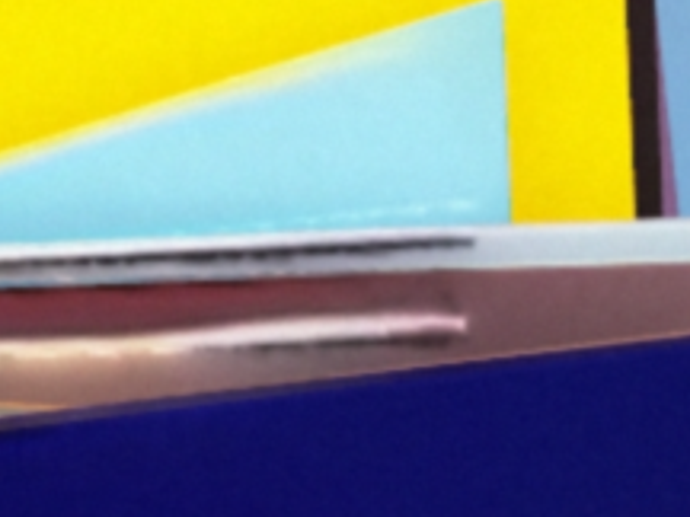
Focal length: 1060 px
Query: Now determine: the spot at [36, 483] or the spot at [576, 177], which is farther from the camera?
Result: Looks like the spot at [576, 177].
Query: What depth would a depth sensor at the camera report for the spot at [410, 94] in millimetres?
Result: Estimated at 117 millimetres.
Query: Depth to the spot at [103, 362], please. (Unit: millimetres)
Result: It's roughly 101 millimetres from the lens.
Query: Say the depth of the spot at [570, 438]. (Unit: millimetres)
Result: The spot at [570, 438] sits about 102 millimetres away.
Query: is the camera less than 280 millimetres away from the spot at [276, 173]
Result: yes
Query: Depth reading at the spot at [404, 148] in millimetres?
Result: 118 millimetres.
